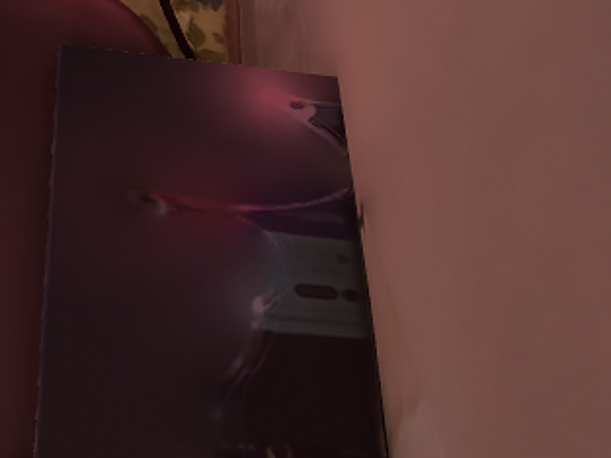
Operator: Determine the distance from pixel (26, 115) to the dark rectangular slab near (237, 269). Answer in a sentence.
Robot: distance from pixel (26, 115) to the dark rectangular slab near (237, 269) is roughly 10.1 centimeters
Operator: Find the distance between pixel (246, 104) and the camera. Answer in a sentence.
Robot: Along the camera's viewing axis, pixel (246, 104) is 41.5 centimeters out.
Operator: Find the depth of pixel (168, 195). Answer in a sentence.
Robot: The depth at pixel (168, 195) is 38.4 centimeters.
Operator: How far is it from pixel (22, 416) over to pixel (246, 104)? Answer in a sentence.
Robot: Pixel (22, 416) and pixel (246, 104) sit about 14.3 centimeters from each other.
Operator: What distance separates pixel (162, 164) from the camera? Answer in a sentence.
Robot: Measured from the camera, pixel (162, 164) is 39.1 centimeters away.
Operator: Can you estimate how far pixel (47, 281) is from pixel (8, 260)? Answer in a sentence.
Robot: Pixel (47, 281) lies at a distance from pixel (8, 260) of about 2.5 centimeters.
Operator: Estimate the camera's range to pixel (26, 115). Answer in a sentence.
Robot: The depth at pixel (26, 115) is 40.3 centimeters.
Operator: What's the camera's distance to the dark rectangular slab near (237, 269)? Answer in a sentence.
Robot: The range from the camera to the dark rectangular slab near (237, 269) is 37.6 centimeters.
